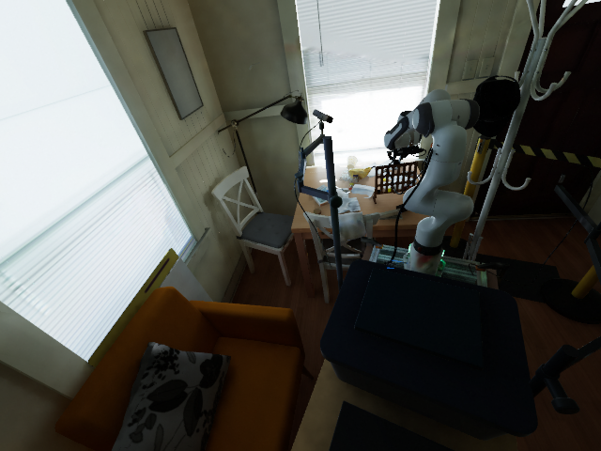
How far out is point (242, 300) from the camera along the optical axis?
7.287 ft

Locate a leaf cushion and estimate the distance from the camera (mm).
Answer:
(187, 401), 1073 mm

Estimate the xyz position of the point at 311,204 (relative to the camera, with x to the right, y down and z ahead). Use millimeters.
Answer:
(78, -152, 1868)

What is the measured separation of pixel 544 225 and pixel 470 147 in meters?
1.066

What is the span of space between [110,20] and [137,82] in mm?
251

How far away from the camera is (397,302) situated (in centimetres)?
90.0

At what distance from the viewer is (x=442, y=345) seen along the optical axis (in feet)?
2.520

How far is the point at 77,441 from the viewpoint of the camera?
2.996 feet

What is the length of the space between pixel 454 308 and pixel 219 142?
1986mm

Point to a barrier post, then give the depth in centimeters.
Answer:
(585, 300), 171.0 centimeters

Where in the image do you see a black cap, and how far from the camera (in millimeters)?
(501, 102), 1127 millimeters

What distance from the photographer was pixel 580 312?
5.504 feet

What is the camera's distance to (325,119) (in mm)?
1214

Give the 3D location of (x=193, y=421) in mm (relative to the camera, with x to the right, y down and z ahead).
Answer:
(-435, 798, 1061)

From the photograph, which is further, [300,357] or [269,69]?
[269,69]

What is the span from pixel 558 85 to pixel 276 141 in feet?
5.860

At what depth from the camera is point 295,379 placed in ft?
4.141

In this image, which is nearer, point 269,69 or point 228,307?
point 228,307

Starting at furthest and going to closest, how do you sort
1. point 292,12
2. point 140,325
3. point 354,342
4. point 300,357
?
1. point 292,12
2. point 300,357
3. point 140,325
4. point 354,342

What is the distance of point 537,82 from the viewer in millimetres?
1131

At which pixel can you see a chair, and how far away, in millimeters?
(260,234), 2107 millimeters

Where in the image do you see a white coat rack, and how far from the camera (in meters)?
[503,158], 1.338 meters
